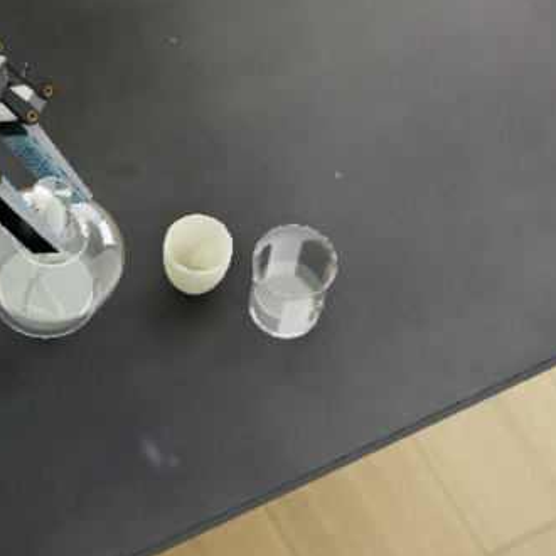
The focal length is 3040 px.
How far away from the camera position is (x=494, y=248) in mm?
1955

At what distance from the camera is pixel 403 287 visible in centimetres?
193.4

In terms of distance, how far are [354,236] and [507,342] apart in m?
0.120

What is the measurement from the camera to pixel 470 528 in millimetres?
2685

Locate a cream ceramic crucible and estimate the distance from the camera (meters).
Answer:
[197,263], 1.920 meters

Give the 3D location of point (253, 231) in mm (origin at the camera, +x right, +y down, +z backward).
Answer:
(-16, -30, -1941)

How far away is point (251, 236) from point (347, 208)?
0.220 feet

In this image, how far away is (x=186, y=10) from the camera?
201.9 centimetres

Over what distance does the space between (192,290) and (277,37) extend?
0.215 metres

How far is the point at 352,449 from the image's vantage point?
187.3cm

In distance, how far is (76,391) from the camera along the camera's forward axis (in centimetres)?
187.1

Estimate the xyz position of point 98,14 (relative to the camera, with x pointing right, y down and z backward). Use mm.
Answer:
(-119, -175, -2010)

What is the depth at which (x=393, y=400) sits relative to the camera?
189.3 cm

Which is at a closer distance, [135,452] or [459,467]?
[135,452]

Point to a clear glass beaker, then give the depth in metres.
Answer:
[287,310], 1.872 metres

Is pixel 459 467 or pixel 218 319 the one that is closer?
pixel 218 319

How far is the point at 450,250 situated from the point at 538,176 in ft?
0.278

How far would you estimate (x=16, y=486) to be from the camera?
6.021 feet
